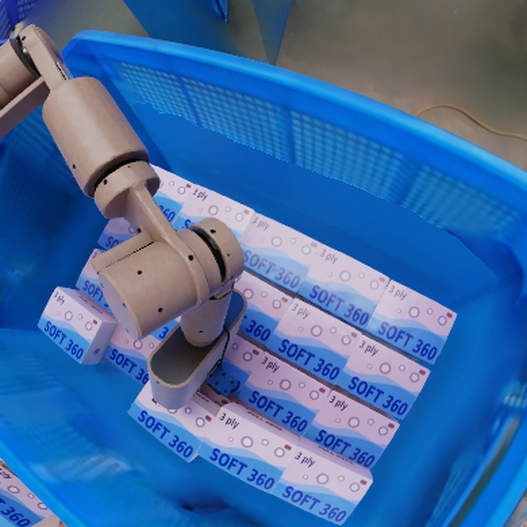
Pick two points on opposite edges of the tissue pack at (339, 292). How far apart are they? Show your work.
Physical size: about 9.0 cm
Opposite edges: (329, 312), (356, 260)
Apparent size = sqrt((356 - 329)^2 + (312 - 260)^2) = 59 px
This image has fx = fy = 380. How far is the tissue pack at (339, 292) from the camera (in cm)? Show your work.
Distance from the camera = focal length * physical size / apparent size = 380 * 9.0 / 59 = 58.0 cm
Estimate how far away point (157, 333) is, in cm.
63.4
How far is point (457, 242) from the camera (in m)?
0.437
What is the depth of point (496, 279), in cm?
43.9
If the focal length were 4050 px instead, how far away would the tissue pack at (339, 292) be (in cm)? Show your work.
Distance from the camera = focal length * physical size / apparent size = 4050 * 9.0 / 59 = 617.8 cm
